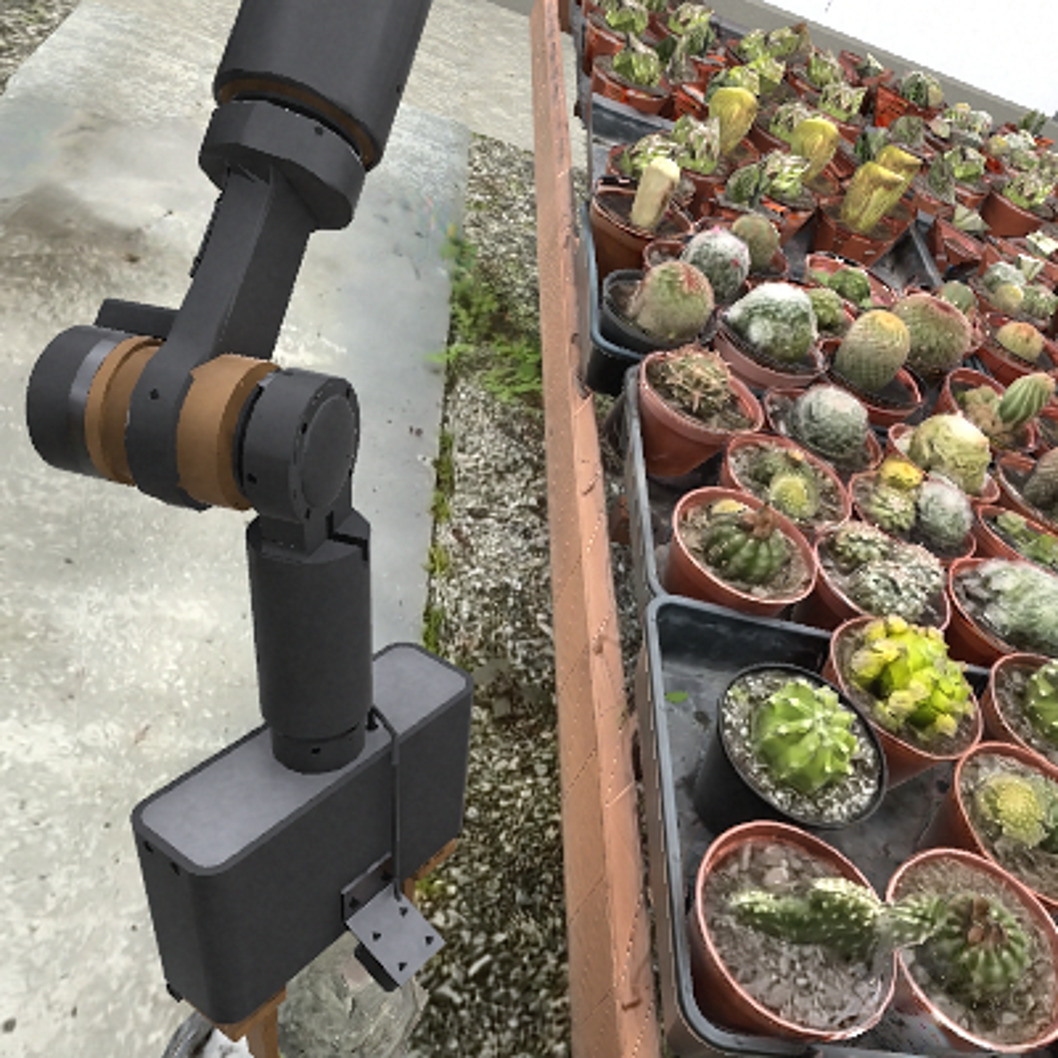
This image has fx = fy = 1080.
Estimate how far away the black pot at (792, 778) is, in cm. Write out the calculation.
True span ≈ 9.7 cm
Opposite edges: (706, 750), (880, 746)
Apparent span = sqrt((880 - 706)^2 + (750 - 746)^2) = 174 px
Depth = focal length * true span / apparent span = 1080 * 9.7 / 174 = 60.2 cm
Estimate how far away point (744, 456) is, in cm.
77.5
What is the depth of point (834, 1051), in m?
0.476
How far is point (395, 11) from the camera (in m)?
0.380
